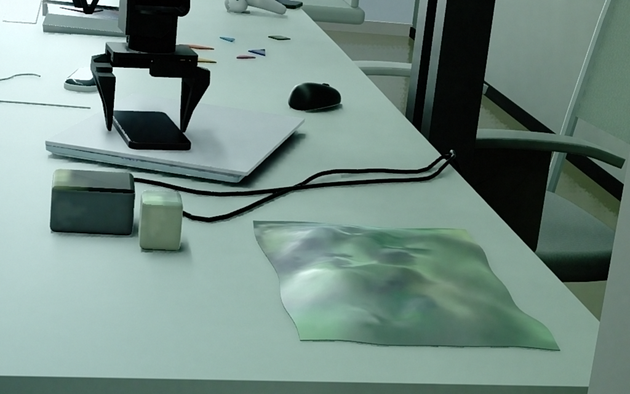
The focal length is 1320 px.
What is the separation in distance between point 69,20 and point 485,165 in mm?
768

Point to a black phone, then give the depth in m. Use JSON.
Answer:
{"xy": [146, 132], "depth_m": 1.578}

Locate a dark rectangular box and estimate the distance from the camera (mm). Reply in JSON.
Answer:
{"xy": [97, 207], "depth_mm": 1274}

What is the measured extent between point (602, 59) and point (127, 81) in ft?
3.928

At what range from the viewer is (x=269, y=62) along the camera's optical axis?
2258mm

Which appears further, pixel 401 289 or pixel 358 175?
pixel 358 175

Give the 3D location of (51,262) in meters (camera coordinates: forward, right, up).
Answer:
(1.198, -0.239, -0.059)

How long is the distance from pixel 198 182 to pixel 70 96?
43.0 centimetres

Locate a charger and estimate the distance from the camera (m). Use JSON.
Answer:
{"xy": [169, 210], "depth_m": 1.244}

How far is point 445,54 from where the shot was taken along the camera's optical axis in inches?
78.00

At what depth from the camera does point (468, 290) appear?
3.957ft

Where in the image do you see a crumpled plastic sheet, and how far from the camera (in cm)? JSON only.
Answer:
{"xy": [363, 268], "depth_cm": 122.3}

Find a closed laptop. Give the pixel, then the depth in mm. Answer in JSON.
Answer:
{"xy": [221, 154], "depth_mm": 1554}

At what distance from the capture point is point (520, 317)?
1170 mm

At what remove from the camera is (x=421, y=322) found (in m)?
1.126

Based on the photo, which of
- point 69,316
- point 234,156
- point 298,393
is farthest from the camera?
point 234,156

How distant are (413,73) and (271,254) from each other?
35.25 inches

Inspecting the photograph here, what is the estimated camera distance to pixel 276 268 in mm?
1239

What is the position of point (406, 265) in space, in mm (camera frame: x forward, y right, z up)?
(1251, 87, -64)

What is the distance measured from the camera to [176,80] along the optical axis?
203.4 centimetres

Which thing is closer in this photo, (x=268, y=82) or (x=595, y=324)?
(x=595, y=324)

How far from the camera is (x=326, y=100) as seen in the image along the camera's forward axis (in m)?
1.927
